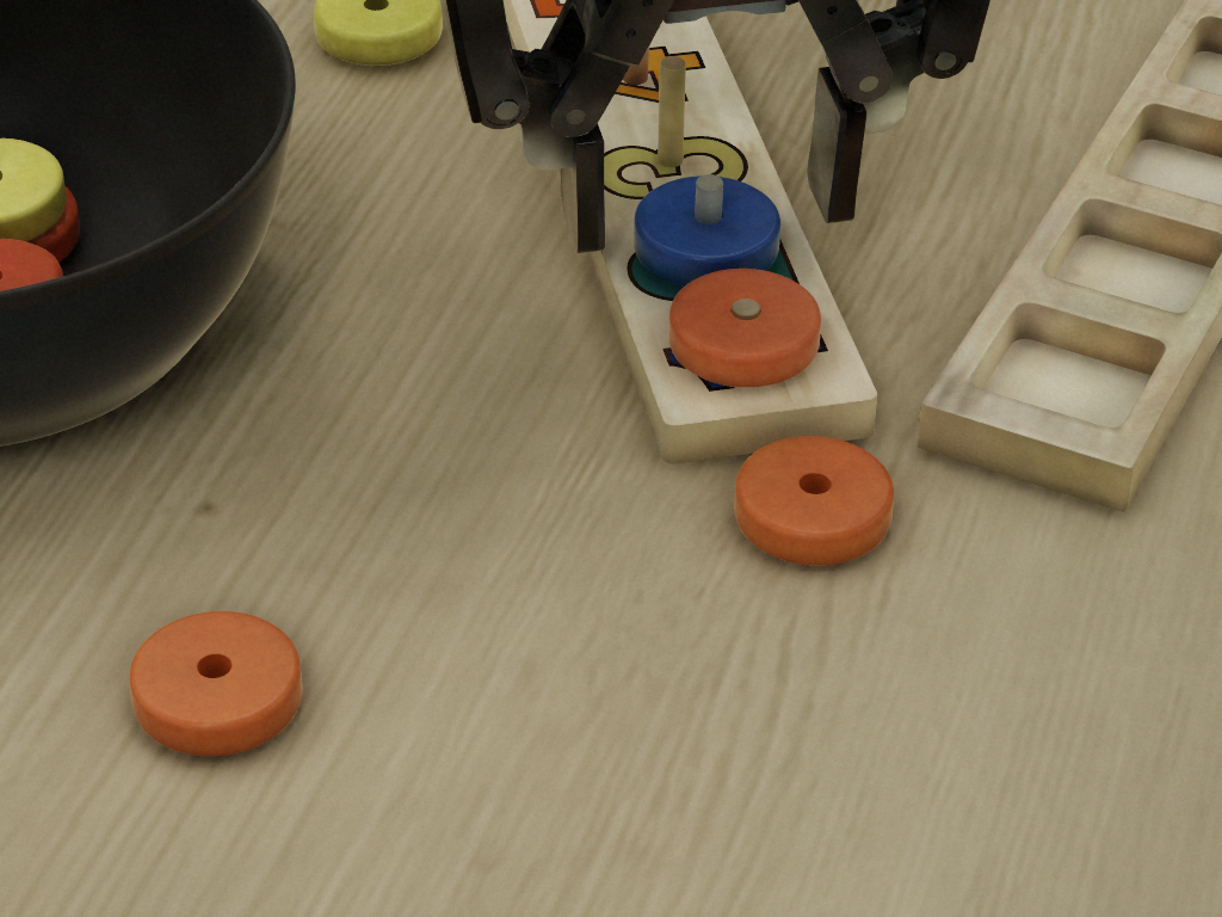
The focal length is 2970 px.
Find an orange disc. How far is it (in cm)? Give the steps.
Location: (233, 657)
Opposite edges: (128, 683), (301, 683)
Size in the image = 301 − 128 = 173 px
Actual size ≈ 3.7 cm
Depth = focal length × actual size / size in the image = 2970 × 3.7 / 173 = 63.5 cm
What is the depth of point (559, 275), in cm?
77.7
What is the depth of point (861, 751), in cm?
64.6
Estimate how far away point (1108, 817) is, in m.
0.632
